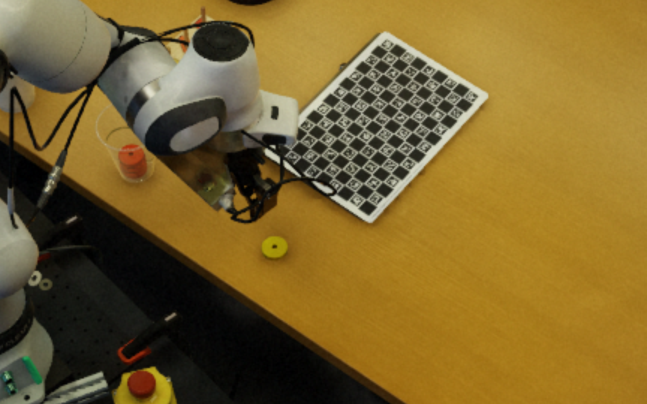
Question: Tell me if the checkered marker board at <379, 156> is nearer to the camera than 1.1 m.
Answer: no

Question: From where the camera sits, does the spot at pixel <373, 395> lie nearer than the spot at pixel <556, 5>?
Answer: no

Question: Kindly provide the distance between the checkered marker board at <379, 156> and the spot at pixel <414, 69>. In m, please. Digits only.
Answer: 0.17

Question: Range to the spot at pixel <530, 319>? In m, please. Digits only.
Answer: 2.39

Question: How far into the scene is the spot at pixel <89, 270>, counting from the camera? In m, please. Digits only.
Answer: 2.53

